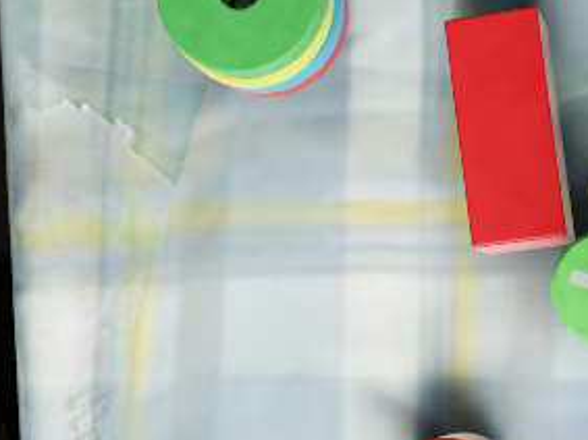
how far is the red block at 508,156 from the surface at 493,380 in real life
Give it in centimeters. Return JSON.
=> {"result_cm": 6.2}
Distance of the red block at 508,156 from the lens, in centimeters? Return JSON.
=> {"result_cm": 40.6}
I want to know how far the surface at 69,250 is from the camera. Give it in centimeters. Return JSON.
=> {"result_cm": 46.1}
Could you estimate how far the surface at 456,316 is from the camera, in centimeters? Return JSON.
=> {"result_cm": 43.2}
Distance of the surface at 335,13 from the lens, in centimeters? Return JSON.
=> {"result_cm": 43.1}
Tell me the distance from the camera to the surface at 493,380. Give it in centimeters. Return JSON.
=> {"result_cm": 42.8}
